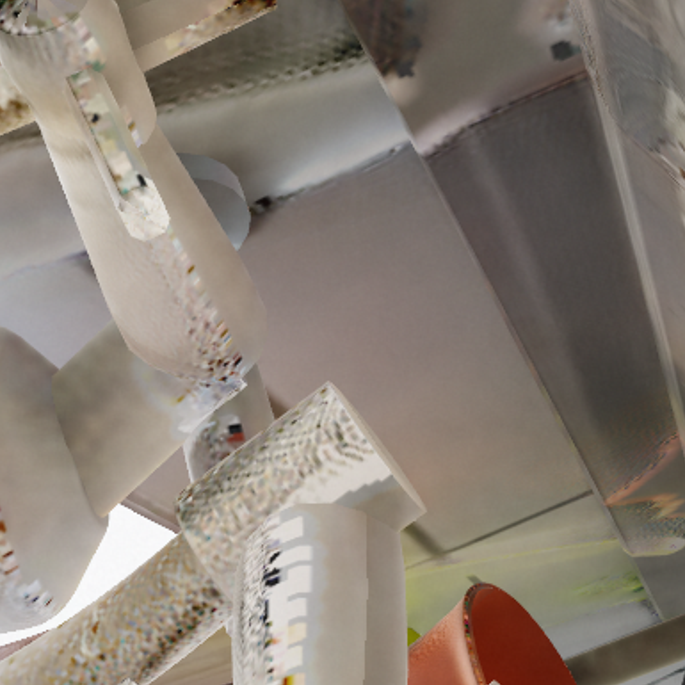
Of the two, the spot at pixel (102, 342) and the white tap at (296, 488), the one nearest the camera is the white tap at (296, 488).
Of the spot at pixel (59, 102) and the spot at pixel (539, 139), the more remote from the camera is the spot at pixel (539, 139).
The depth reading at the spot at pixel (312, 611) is 13.0 cm.
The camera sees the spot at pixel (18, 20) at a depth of 11.9 cm.
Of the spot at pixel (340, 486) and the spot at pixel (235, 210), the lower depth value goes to the spot at pixel (340, 486).
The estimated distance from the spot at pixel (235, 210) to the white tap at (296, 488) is 8.5 cm.
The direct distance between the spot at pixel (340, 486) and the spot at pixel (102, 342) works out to 5.5 cm.
